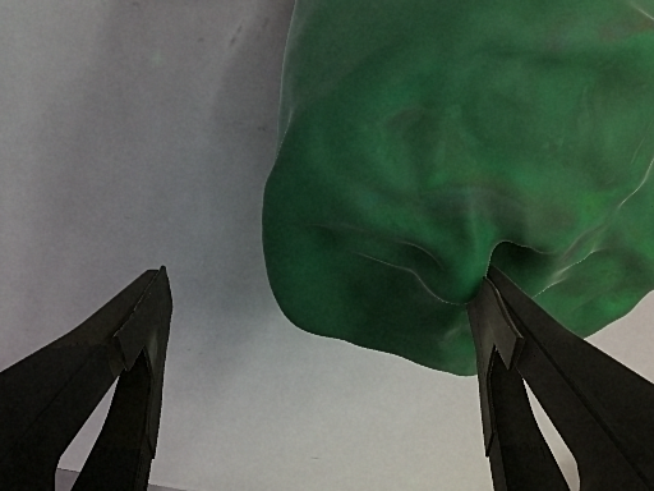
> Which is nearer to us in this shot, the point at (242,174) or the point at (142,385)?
the point at (142,385)
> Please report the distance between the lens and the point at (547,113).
11.8 cm
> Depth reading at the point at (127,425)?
12.2 cm
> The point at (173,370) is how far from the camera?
38.9 cm
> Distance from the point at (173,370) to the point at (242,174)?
17.1 cm
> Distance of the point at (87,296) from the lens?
33.8 cm
